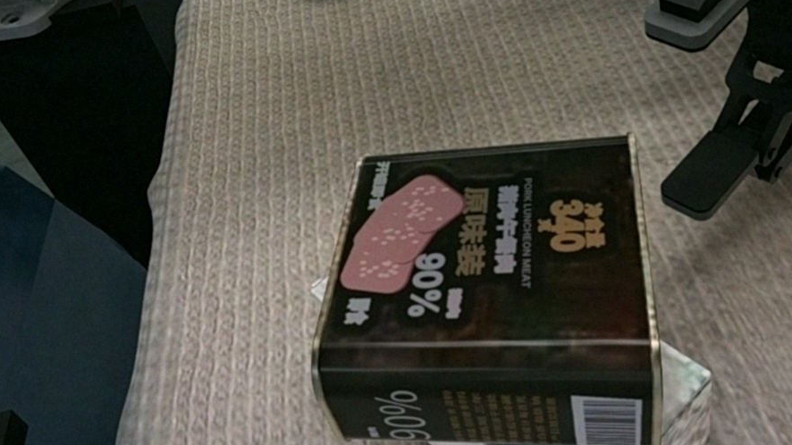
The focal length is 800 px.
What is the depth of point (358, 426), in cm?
22.8
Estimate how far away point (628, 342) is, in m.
0.20
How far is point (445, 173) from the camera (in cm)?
25.8
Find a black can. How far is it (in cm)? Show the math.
Location: (459, 278)
Edges: (325, 291), (654, 291)
Size in the image = 654 - 325 = 329 px
True size ≈ 9.2 cm
Distance from the camera = focal length * true size / size in the image = 800 * 9.2 / 329 = 22.4 cm
